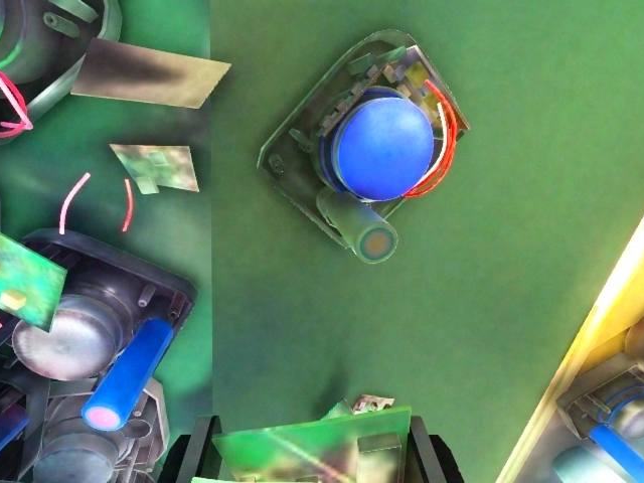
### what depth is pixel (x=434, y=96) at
~15.7 centimetres

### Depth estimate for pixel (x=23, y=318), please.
~13.3 centimetres

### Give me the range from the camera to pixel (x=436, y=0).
~18.0 centimetres

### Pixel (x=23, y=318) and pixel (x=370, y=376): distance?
~26.6 centimetres

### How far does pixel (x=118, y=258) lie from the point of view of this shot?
~18.2 centimetres

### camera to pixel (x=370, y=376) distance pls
~29.5 centimetres

